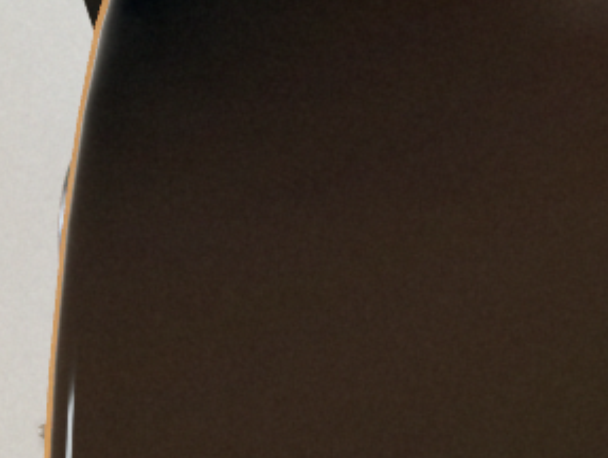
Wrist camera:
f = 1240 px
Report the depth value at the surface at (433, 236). Somewhere near 70 millimetres.
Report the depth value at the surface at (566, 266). Somewhere near 68 millimetres.
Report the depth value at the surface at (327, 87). Somewhere near 76 millimetres.
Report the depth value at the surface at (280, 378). Somewhere near 67 millimetres.
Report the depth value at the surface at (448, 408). Somewhere near 66 millimetres.
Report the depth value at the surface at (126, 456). Somewhere near 66 millimetres.
